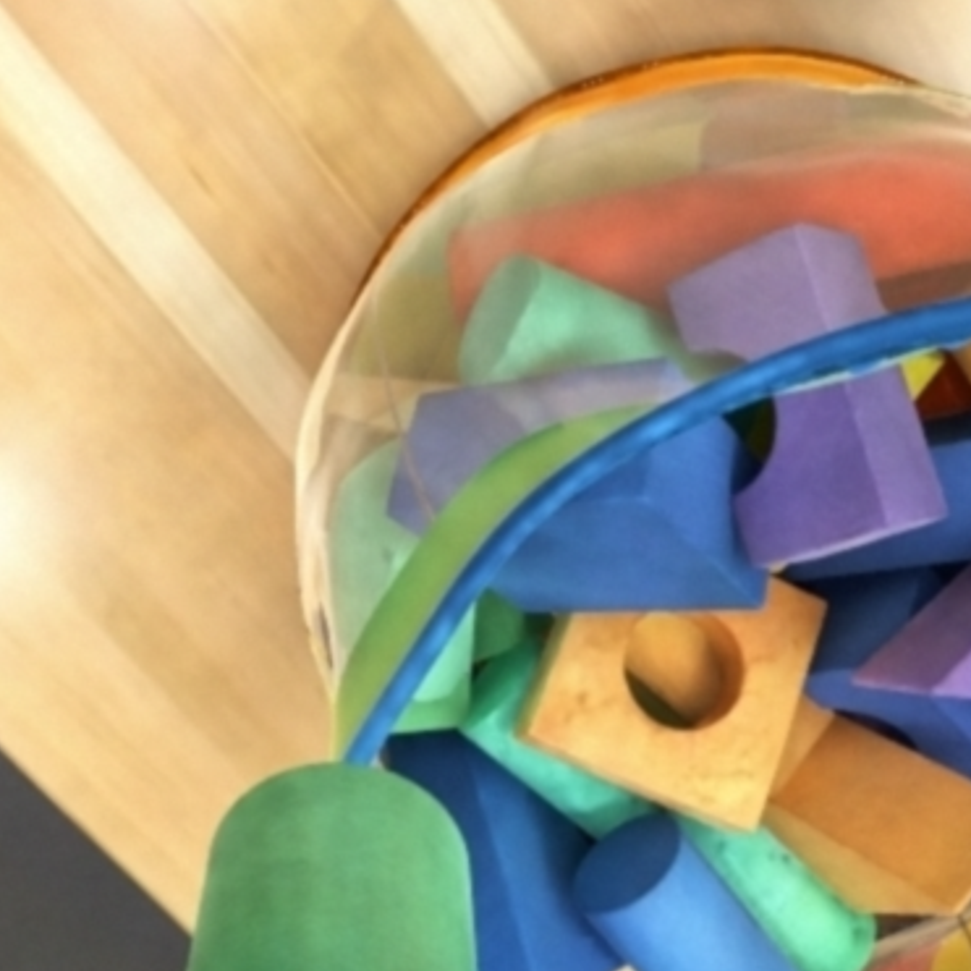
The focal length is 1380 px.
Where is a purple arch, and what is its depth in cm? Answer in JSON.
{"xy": [849, 438], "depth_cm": 32.4}
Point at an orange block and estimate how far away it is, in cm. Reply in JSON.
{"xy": [752, 736], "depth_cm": 40.3}
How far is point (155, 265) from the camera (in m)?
0.501
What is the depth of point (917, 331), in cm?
20.9
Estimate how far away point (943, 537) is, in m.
0.393
